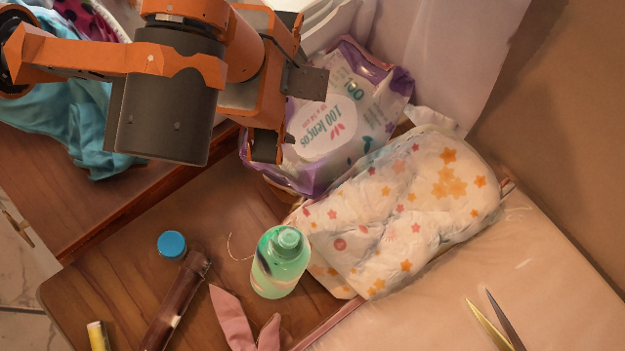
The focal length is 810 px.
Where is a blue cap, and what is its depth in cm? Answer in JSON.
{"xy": [177, 242], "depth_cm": 91.3}
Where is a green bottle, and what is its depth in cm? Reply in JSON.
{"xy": [268, 282], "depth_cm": 84.0}
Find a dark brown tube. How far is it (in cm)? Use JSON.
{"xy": [172, 316], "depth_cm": 88.2}
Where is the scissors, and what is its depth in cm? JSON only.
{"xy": [515, 345], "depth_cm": 86.9}
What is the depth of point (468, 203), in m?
0.885
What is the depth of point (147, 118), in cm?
44.9
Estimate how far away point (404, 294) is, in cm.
88.6
